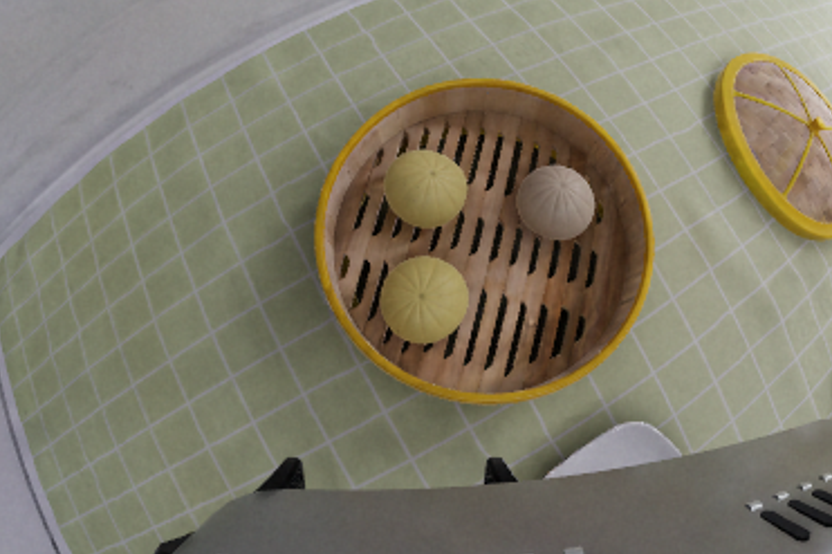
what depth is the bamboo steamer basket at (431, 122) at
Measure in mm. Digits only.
314
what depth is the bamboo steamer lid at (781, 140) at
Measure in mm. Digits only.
297
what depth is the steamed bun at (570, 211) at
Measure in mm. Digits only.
263
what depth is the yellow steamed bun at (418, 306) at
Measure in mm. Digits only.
257
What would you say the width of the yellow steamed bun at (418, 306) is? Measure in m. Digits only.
0.053
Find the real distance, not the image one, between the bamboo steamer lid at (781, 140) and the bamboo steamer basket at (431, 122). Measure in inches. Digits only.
13.1
